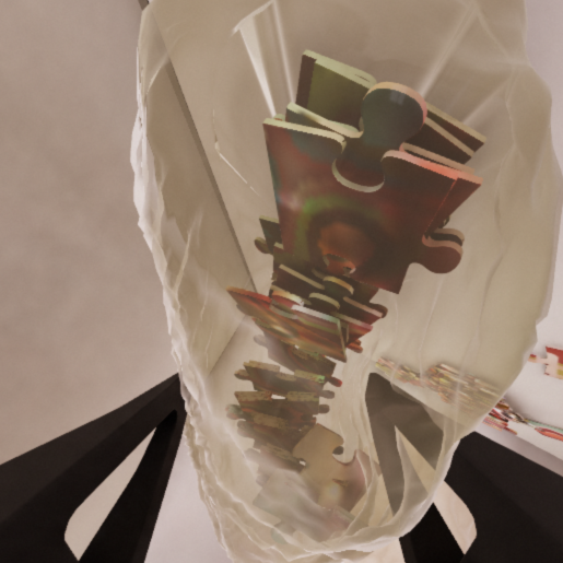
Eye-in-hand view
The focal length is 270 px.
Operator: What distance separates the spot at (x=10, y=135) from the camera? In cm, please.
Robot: about 9.3 cm
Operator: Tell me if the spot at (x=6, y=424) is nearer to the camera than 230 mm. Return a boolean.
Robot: true
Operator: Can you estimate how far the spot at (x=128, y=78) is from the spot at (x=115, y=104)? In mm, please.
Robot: about 12 mm
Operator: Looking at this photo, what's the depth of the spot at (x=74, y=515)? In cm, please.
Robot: about 21.7 cm
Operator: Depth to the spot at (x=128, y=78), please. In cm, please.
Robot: about 11.9 cm
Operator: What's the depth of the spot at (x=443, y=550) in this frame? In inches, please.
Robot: about 2.6 in
